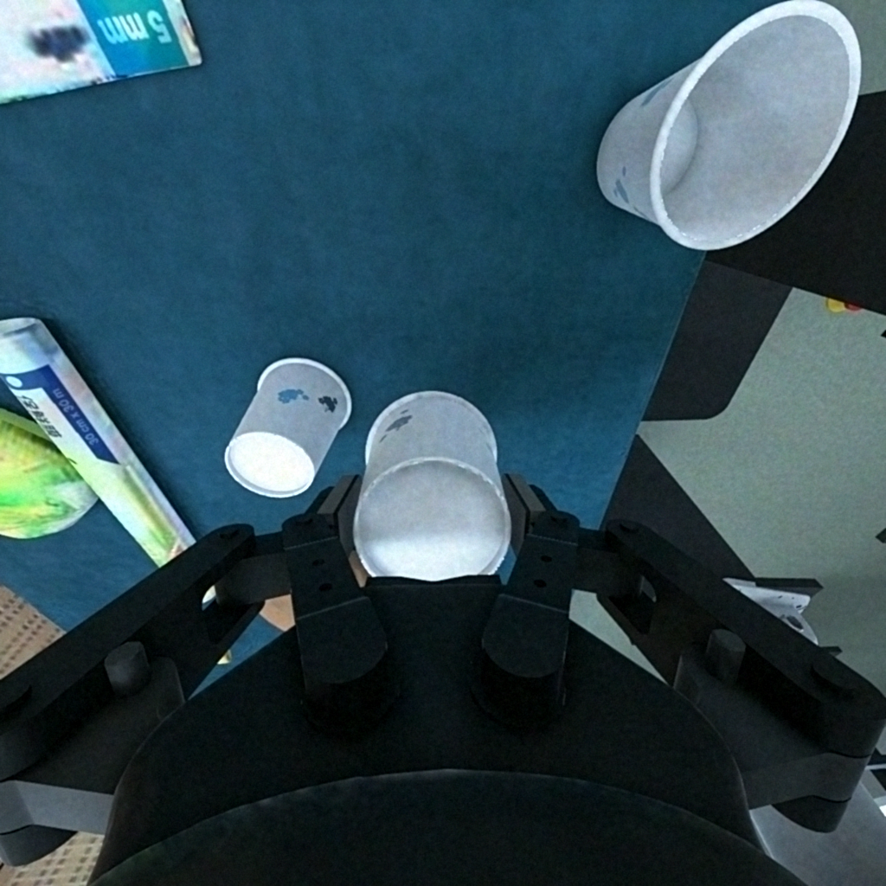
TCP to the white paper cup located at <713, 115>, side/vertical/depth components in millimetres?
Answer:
right 147 mm, then up 174 mm, then forward 83 mm
